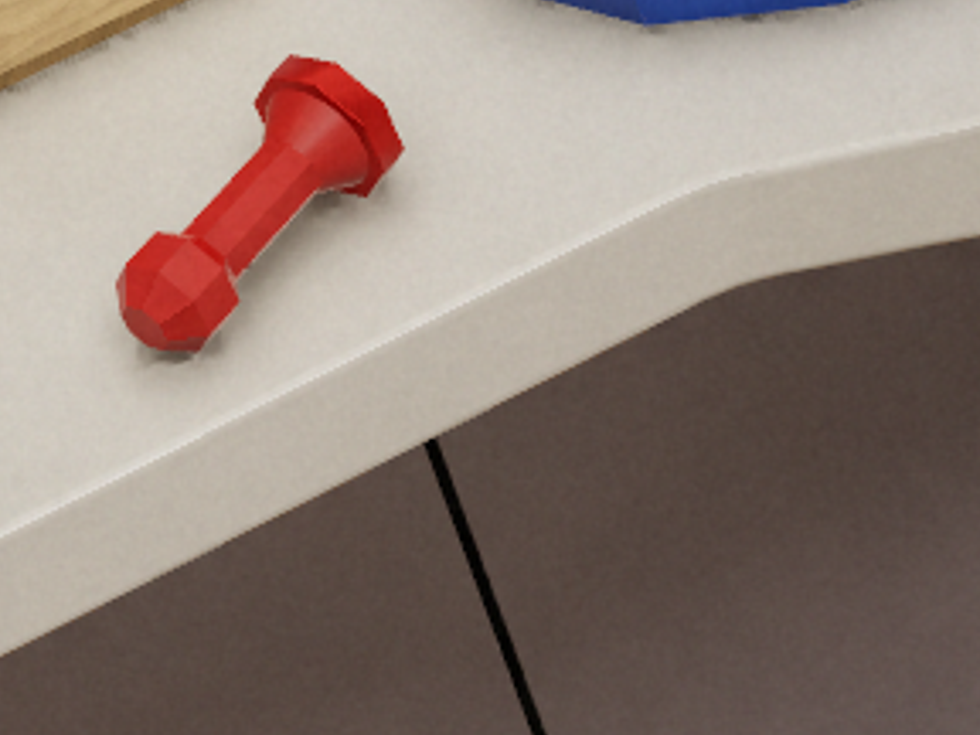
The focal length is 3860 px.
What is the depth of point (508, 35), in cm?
75.9
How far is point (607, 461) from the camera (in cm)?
146.6
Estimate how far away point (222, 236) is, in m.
0.70
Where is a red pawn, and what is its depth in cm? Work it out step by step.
Position in the image: (341, 137)
Opposite edges: (126, 328), (365, 88)
Apparent size = √((365 − 126)² + (328 − 88)²) = 339 px
Physical size ≈ 6.4 cm
Depth = focal length × physical size / apparent size = 3860 × 6.4 / 339 = 72.9 cm
